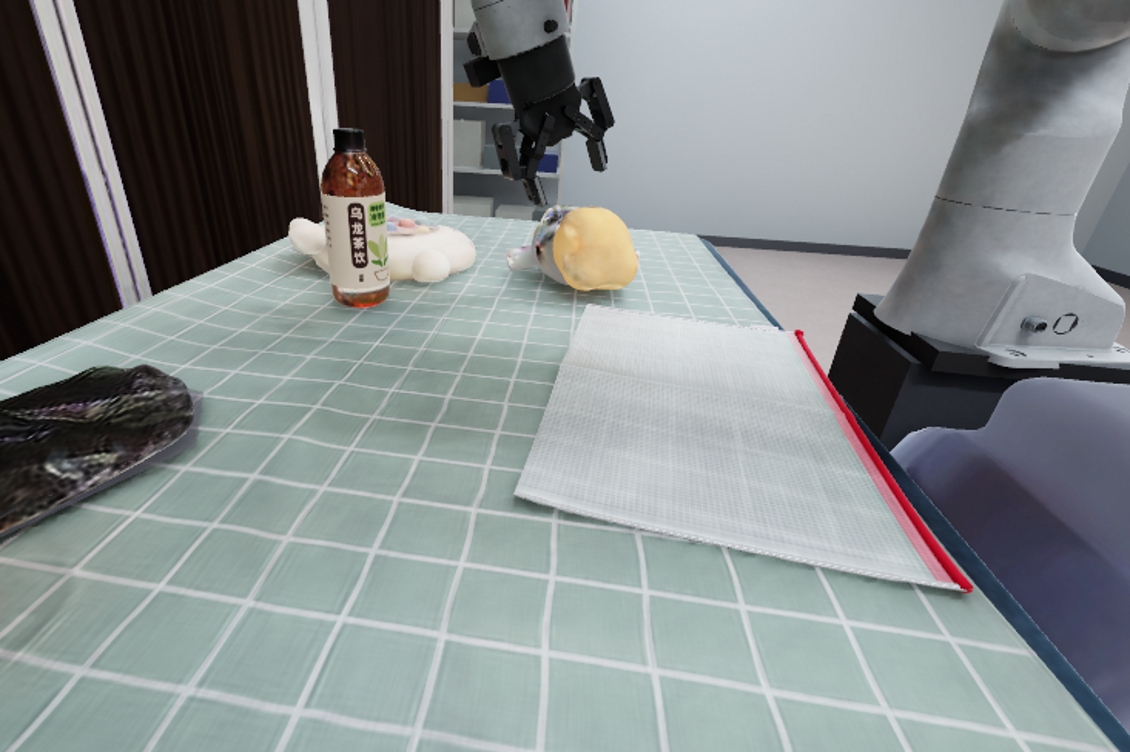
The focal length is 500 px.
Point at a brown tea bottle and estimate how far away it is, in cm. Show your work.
Location: (355, 222)
Edge pixels: (350, 152), (360, 308)
Size in pixels = sqrt((360 - 350)^2 + (308 - 152)^2) = 156 px
Physical size: about 16.4 cm
Depth = focal length * physical size / size in pixels = 500 * 16.4 / 156 = 52.6 cm
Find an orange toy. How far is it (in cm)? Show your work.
Location: (574, 261)
Edge pixels: (533, 232), (638, 261)
Size in pixels = sqrt((638 - 533)^2 + (261 - 232)^2) = 109 px
Physical size: about 13.6 cm
Depth = focal length * physical size / size in pixels = 500 * 13.6 / 109 = 62.4 cm
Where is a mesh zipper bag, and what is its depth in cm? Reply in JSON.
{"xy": [722, 392], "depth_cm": 42.6}
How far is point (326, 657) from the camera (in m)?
0.214
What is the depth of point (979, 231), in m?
0.487
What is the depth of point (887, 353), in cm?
55.9
